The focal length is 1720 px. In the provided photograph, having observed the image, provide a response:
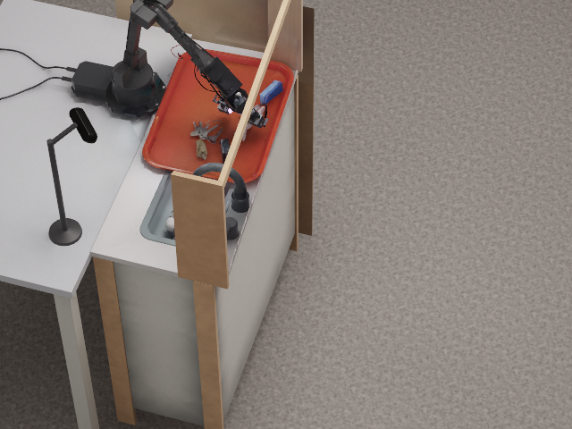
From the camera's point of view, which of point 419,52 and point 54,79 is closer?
point 54,79

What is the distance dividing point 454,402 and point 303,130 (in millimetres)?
835

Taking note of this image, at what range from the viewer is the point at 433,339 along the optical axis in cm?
474.7

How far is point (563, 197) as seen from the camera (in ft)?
16.599

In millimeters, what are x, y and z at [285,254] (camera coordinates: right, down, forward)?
(-1, 111, 4812)

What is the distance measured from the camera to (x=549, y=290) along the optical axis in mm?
4848

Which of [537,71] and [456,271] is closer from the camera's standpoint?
[456,271]

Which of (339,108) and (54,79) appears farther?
(339,108)

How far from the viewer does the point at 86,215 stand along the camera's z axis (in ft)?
13.396

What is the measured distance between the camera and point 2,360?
15.453 feet

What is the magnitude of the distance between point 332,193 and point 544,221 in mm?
624

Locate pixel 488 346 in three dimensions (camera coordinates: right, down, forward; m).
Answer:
(0.557, 0.363, 4.731)

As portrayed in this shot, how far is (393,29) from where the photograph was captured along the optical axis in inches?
216.49

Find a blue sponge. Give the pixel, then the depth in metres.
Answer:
(273,88), 4.285 metres

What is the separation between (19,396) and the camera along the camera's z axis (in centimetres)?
463.7

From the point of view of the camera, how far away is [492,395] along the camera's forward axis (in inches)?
182.34

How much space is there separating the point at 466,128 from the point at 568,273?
0.606 m

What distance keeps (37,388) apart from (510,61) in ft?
6.025
